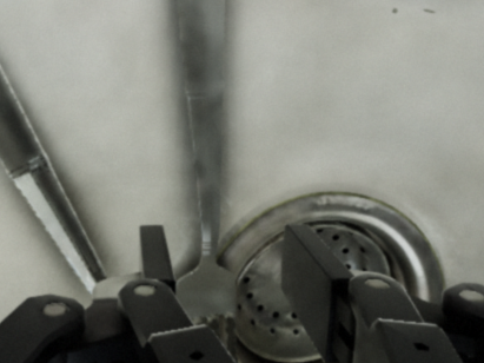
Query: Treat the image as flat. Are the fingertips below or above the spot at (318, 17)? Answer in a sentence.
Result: In the image, the fingertips are below the spot at (318, 17).
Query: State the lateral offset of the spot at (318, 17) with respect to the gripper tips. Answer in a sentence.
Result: The left/right displacement of the spot at (318, 17) relative to the tool tip is 5.2 cm to the right.
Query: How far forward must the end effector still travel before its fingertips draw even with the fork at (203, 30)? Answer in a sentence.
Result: Projected onto the approach axis, the distance from the fingertips to the fork at (203, 30) comes to 5.7 cm.
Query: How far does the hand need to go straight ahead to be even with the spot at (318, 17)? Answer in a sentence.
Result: In the gripper's forward direction, the gap from the tips to the spot at (318, 17) measures 6.8 cm.
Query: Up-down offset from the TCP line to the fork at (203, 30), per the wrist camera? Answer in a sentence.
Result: The gripper's vertical error to the fork at (203, 30), expressed in its own frame, is 6.5 cm up.
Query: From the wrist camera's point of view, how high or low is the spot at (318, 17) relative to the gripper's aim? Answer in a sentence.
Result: In the gripper frame, the vertical correction needed to align with the spot at (318, 17) is 7.0 cm up.
